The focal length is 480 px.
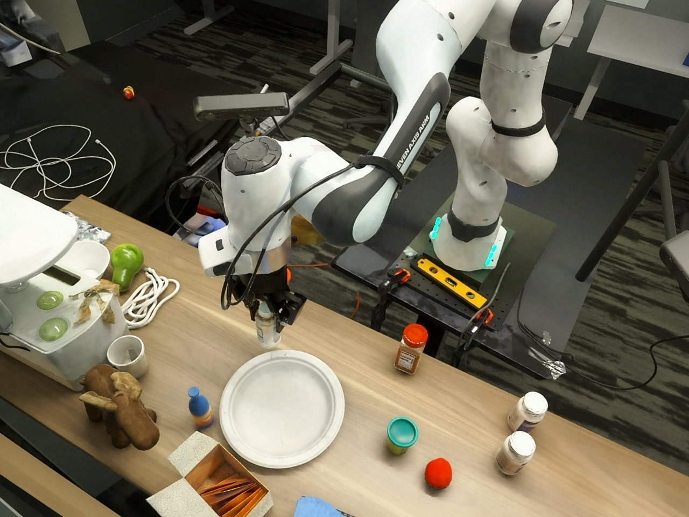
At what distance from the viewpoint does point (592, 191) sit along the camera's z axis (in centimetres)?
152.6

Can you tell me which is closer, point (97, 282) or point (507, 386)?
point (97, 282)

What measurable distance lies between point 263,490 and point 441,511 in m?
0.284

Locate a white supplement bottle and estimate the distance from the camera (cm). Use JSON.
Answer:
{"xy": [505, 465], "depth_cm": 79.4}

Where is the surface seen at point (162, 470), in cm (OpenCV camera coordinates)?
(-29.6, 34.5, 78.6)

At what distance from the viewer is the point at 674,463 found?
6.290 ft

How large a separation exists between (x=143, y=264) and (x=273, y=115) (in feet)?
1.478

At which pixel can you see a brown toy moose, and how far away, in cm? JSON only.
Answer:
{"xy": [104, 386], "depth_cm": 75.0}

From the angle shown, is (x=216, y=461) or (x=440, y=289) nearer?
(x=216, y=461)

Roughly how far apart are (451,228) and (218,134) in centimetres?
92.7

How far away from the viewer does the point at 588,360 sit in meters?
2.209

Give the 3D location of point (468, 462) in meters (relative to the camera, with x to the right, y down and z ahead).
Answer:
(0.210, 0.347, 0.822)

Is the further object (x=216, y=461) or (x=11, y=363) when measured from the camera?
(x=11, y=363)

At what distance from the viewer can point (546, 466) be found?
825 mm

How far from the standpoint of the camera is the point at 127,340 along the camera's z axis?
0.879 metres

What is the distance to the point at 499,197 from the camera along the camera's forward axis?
106.4 cm

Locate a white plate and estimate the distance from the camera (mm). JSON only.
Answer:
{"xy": [262, 408], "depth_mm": 863}

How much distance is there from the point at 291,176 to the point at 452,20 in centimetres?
28.5

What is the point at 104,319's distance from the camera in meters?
0.812

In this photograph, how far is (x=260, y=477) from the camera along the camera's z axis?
0.788 meters

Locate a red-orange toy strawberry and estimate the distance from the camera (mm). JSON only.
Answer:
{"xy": [434, 474], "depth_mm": 767}
